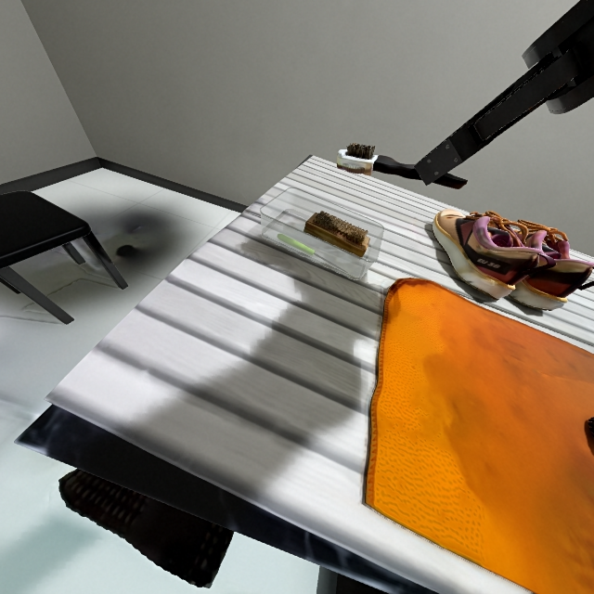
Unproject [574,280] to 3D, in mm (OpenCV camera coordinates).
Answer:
(421, -25, 294)

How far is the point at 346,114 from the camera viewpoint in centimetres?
111.2

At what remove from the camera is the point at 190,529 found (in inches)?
22.75

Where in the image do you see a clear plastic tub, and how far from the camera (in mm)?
[290,214], 363 mm

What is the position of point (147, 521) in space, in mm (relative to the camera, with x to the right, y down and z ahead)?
(-442, 660, 570)

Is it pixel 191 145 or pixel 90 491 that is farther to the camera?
pixel 191 145

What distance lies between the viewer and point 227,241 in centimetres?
28.1

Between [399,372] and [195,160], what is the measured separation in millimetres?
1903

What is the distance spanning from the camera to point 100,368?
6.07 inches

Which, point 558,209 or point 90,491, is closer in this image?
point 90,491

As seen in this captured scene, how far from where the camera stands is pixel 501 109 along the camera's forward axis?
151mm

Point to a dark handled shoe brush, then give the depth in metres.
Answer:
(358, 153), 0.245 metres

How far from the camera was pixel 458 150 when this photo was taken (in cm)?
17.9

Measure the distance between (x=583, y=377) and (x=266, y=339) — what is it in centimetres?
43.1

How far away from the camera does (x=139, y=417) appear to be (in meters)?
0.141

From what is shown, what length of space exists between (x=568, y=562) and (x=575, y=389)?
20.6 cm

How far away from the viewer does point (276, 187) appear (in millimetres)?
425

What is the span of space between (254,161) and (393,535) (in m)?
1.733

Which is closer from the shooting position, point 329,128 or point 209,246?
point 209,246

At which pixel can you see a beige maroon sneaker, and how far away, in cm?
(498, 269), 30.3 cm
